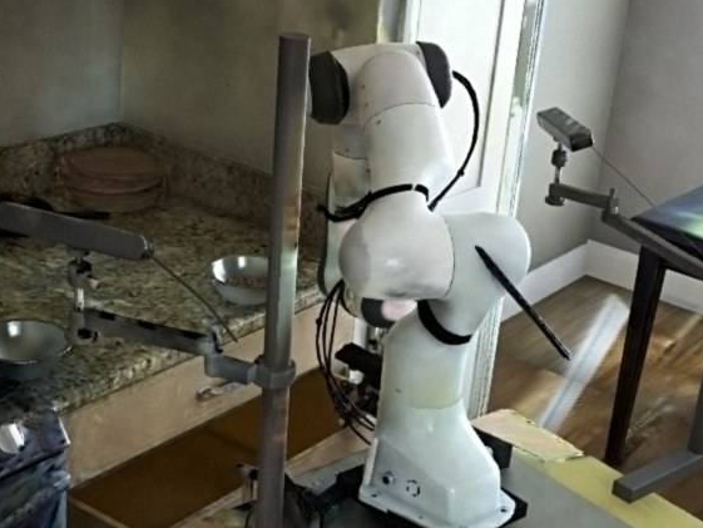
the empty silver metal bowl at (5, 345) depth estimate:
1.9 m
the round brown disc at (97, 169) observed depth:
2.5 m
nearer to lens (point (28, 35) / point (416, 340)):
point (416, 340)
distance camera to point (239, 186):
2.5 m
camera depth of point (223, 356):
1.4 m
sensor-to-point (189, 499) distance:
2.4 m
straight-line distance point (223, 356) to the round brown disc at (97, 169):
1.1 m
